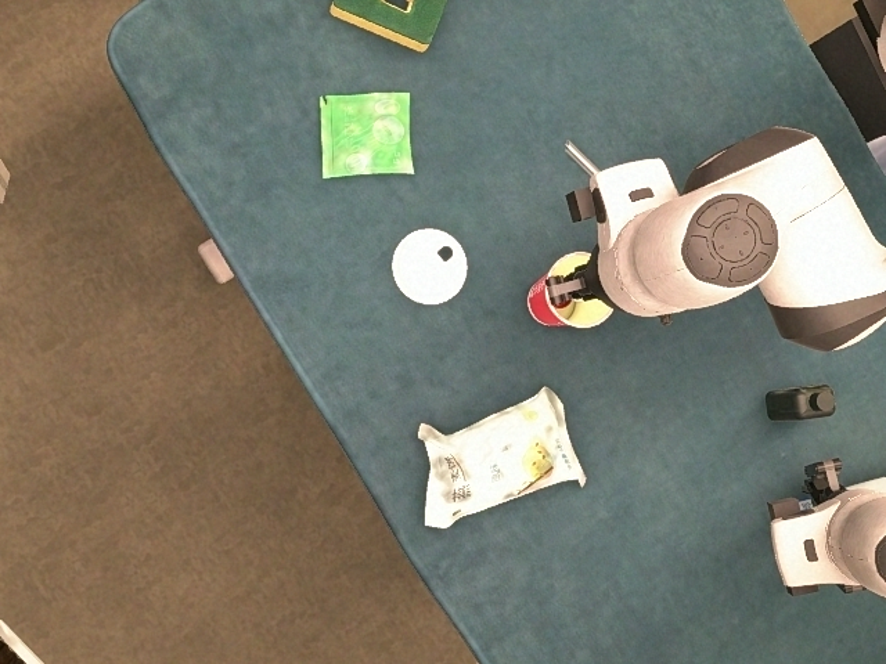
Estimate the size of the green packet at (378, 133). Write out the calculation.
Physical size ~ 9.4 cm
Edges: (321, 136), (409, 132)
Size in the image = sqrt((409 - 321)**2 + (136 - 132)**2) = 88 px
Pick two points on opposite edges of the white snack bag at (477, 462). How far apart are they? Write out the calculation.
Physical size ~ 15.5 cm
Edges: (429, 477), (567, 435)
Size in the image = sqrt((567 - 429)**2 + (477 - 435)**2) = 144 px
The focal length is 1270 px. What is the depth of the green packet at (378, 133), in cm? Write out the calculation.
Distance = focal length * physical size / size in the image = 1270 * 9.4 / 88 = 135.7 cm
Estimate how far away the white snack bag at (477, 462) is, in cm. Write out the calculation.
Distance = focal length * physical size / size in the image = 1270 * 15.5 / 144 = 136.7 cm
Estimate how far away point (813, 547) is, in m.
1.191
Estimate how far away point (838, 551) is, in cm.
116.1
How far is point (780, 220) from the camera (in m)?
0.932
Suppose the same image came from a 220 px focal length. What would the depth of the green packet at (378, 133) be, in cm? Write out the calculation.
Distance = focal length * physical size / size in the image = 220 * 9.4 / 88 = 23.5 cm
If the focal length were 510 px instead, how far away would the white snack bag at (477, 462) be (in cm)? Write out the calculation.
Distance = focal length * physical size / size in the image = 510 * 15.5 / 144 = 54.9 cm
